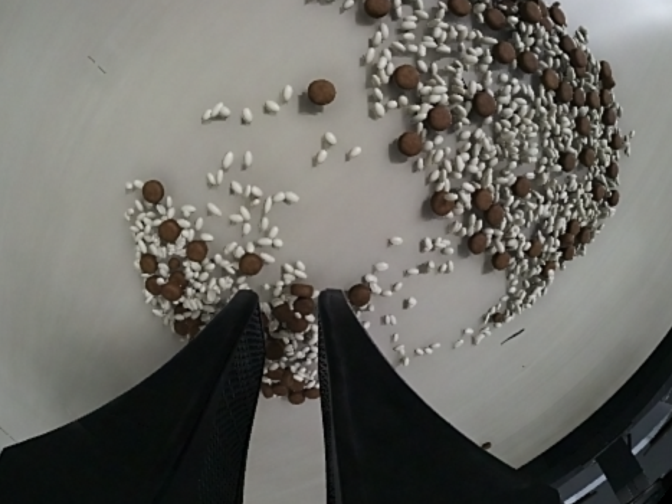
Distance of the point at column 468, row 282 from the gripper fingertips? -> 2.7 inches.
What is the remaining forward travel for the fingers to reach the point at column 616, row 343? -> 0.7 inches.
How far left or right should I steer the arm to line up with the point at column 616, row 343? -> 8.8 inches to the right.
